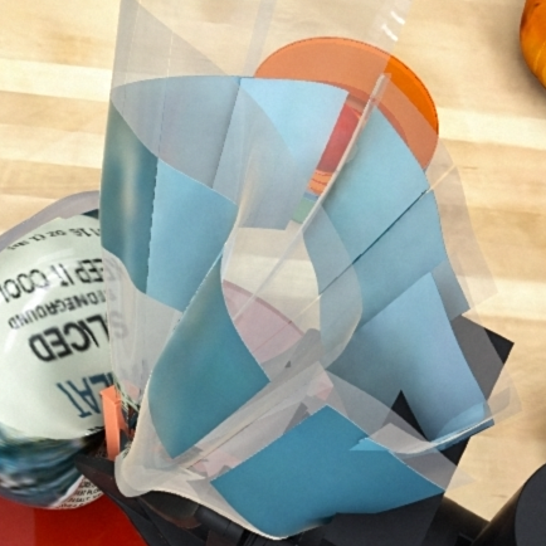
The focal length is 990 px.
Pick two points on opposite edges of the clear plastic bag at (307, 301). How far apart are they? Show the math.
True size ≈ 15.1 cm
Edges: (100, 173), (500, 422)
Size in pixels = √((500 - 100)² + (422 - 173)²) = 471 px
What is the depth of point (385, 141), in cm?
35.2
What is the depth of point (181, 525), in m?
0.354
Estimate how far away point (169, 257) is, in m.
0.319
